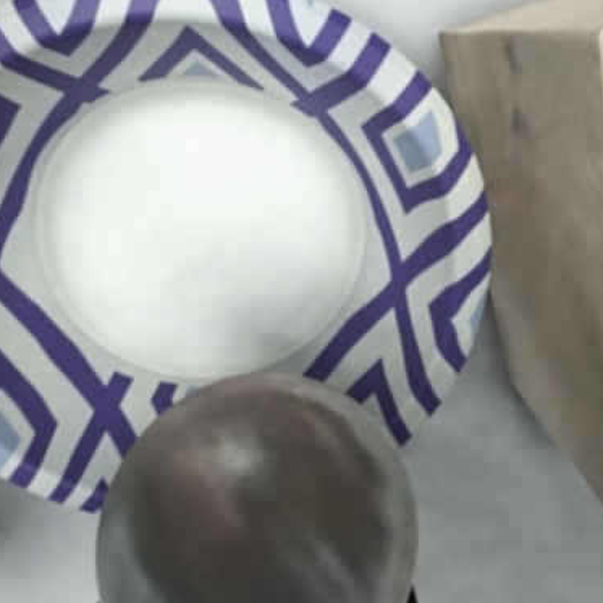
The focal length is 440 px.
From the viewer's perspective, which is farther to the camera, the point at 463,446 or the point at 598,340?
the point at 463,446

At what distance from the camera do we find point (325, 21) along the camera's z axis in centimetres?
7.3

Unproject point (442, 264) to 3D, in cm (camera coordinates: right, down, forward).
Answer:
(3.4, -1.2, 11.2)

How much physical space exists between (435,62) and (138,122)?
0.288ft

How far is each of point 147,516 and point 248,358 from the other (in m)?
0.09

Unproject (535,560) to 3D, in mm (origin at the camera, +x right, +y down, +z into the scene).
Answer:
(104, 106, 249)

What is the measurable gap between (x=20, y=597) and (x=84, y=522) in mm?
52

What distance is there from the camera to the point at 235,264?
0.469 ft

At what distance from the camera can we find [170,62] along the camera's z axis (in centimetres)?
9.0

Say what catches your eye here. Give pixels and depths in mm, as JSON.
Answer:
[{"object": "small cup", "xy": [265, 584], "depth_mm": 73}, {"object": "patterned paper bowl", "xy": [317, 185], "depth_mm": 130}]

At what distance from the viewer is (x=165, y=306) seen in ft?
0.49

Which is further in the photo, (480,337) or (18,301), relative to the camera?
(480,337)

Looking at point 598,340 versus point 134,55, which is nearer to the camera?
point 134,55

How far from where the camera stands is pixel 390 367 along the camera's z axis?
13.6cm

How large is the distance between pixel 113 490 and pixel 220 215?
77mm

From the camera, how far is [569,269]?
10.2 centimetres

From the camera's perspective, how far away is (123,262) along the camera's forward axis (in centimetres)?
13.8

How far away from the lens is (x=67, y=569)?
219mm
